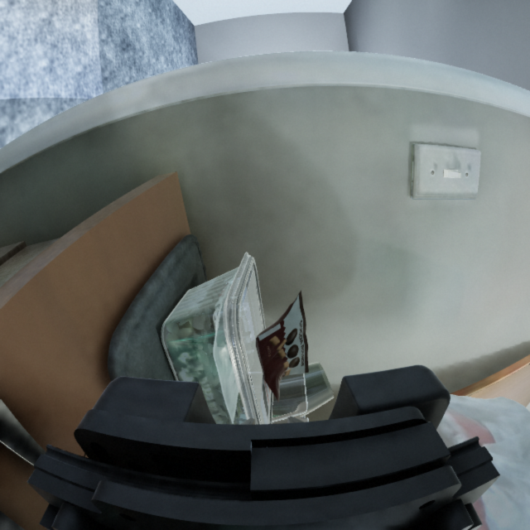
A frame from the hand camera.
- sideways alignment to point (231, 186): left by 42mm
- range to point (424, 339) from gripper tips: 431mm
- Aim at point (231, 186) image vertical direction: up
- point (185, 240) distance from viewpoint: 274mm
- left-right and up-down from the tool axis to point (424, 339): right by 304mm; down by 136mm
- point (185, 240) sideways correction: left by 85mm
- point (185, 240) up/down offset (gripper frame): up by 74mm
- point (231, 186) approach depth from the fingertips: 225mm
